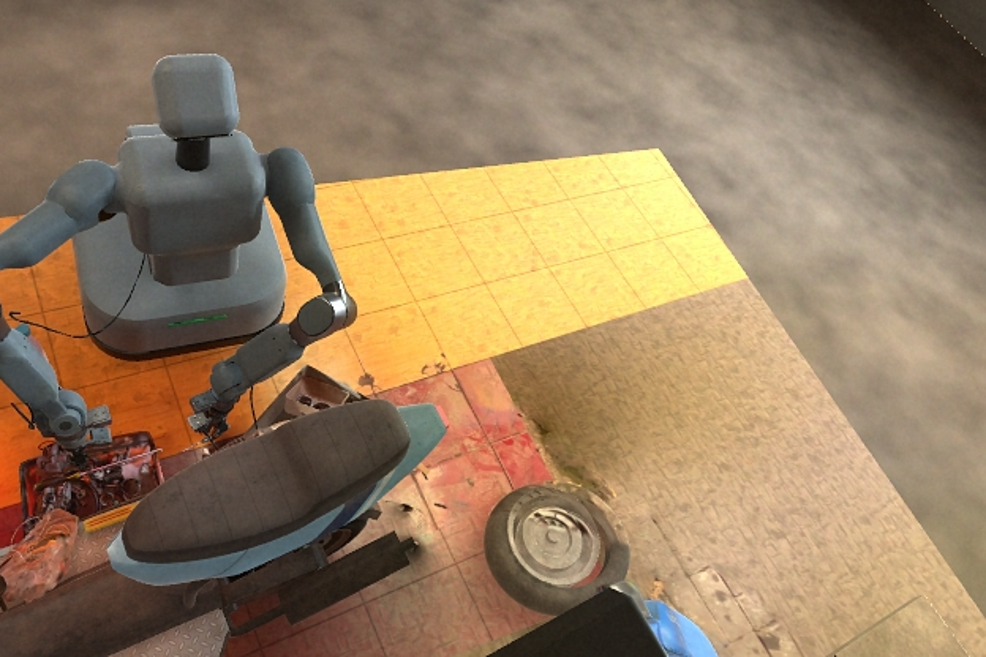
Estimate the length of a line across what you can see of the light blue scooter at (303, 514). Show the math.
Actual size ~ 57.2 cm
Edge pixels: (158, 587), (431, 450)
Size in pixels = sqrt((431 - 158)**2 + (587 - 450)**2) = 305 px
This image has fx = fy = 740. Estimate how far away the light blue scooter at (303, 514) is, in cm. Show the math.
Depth = focal length * actual size / size in pixels = 740 * 57.2 / 305 = 138.8 cm
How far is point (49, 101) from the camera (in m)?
2.669
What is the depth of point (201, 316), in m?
2.068
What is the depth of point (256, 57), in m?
3.060
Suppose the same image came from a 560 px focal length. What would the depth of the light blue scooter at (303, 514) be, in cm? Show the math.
Depth = focal length * actual size / size in pixels = 560 * 57.2 / 305 = 105.0 cm
